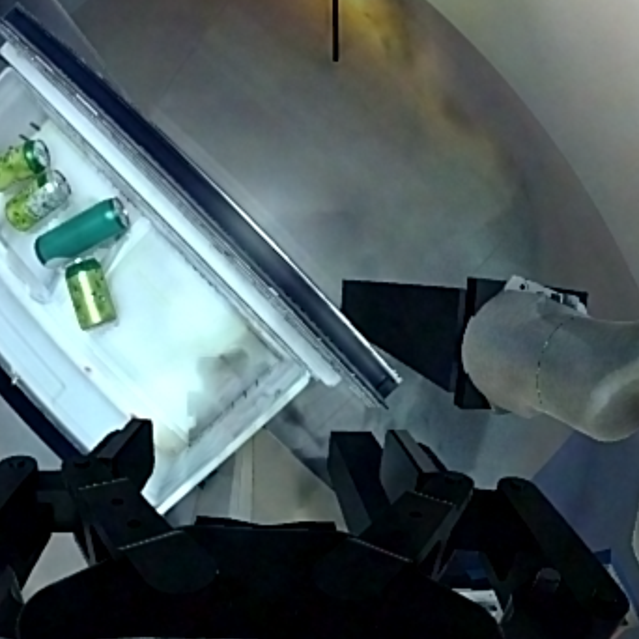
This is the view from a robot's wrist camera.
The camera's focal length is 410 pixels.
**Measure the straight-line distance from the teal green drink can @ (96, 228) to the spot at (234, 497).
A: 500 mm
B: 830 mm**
A

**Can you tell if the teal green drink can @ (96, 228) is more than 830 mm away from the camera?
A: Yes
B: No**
B

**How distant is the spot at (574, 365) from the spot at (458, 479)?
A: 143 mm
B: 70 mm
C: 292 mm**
C

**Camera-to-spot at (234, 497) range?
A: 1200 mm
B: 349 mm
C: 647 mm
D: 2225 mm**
C

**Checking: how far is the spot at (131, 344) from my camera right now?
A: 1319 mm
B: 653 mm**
B

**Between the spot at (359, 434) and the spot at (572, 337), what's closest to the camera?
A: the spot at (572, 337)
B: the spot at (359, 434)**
A

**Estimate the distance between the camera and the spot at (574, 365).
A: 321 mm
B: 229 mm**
A

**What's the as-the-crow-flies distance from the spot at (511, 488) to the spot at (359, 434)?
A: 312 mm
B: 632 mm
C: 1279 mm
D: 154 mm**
C

